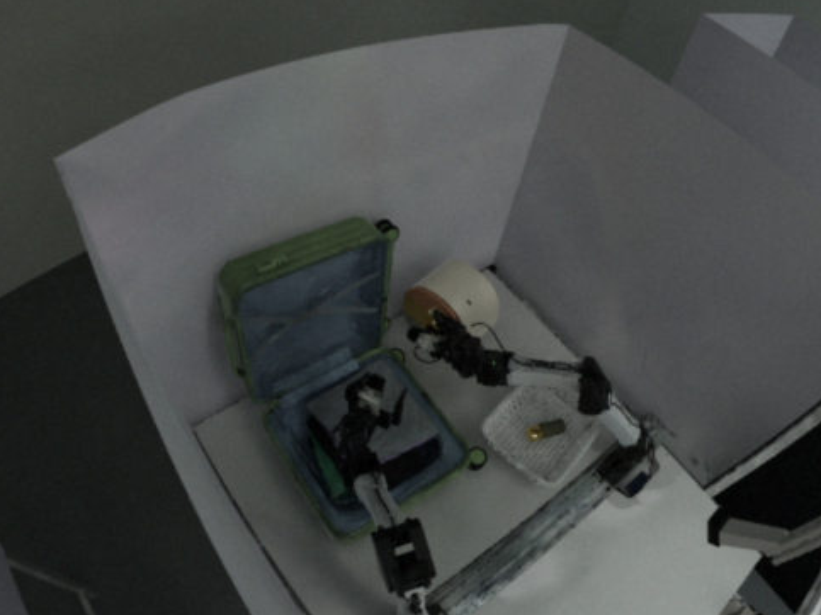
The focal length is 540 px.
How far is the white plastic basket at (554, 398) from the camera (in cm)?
149.6
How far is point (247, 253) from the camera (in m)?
1.135
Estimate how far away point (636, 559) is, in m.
1.358
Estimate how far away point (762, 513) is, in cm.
199.5
